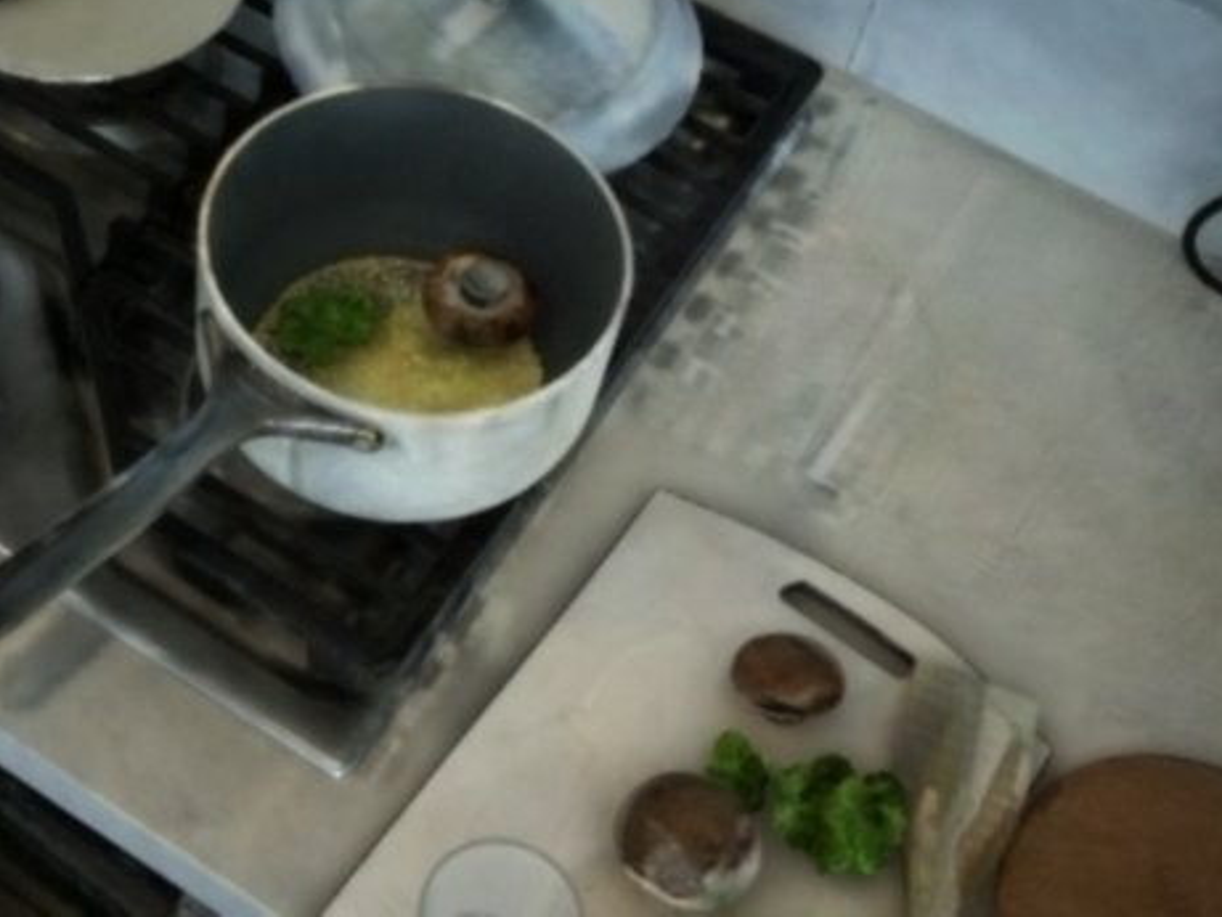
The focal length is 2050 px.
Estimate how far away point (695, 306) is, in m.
1.123
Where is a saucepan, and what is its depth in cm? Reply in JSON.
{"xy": [271, 194], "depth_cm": 101.1}
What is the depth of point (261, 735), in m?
0.941
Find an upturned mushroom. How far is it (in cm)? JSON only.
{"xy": [481, 284], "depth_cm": 100.4}
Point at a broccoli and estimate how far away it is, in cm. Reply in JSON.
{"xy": [828, 828], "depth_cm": 90.6}
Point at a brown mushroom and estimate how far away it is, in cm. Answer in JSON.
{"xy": [685, 852], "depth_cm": 87.8}
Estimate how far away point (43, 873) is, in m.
1.056
